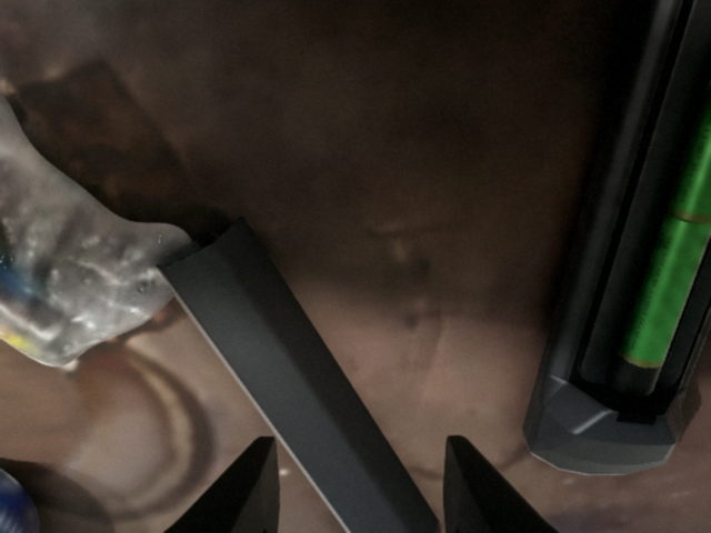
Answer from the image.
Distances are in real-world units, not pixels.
What is the direct line distance between the spot at pixel <333, 121> and the spot at pixel <104, 174>? Answer: 7.3 centimeters
What is the direct line distance between the black battery cover at <281, 343> and the green battery at <640, 342>? Answer: 11.2 centimeters
What is the direct line distance between the spot at pixel <132, 333> and the spot at pixel <582, 73>? Answer: 16.8 centimeters
What is the direct line distance between the spot at pixel <380, 354> and the spot at pixel <379, 245>? Answer: 4.2 centimeters
